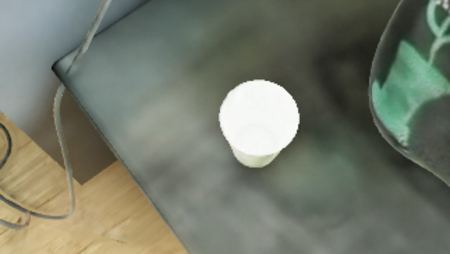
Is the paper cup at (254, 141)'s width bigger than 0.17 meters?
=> no
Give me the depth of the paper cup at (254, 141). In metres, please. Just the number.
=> 0.779
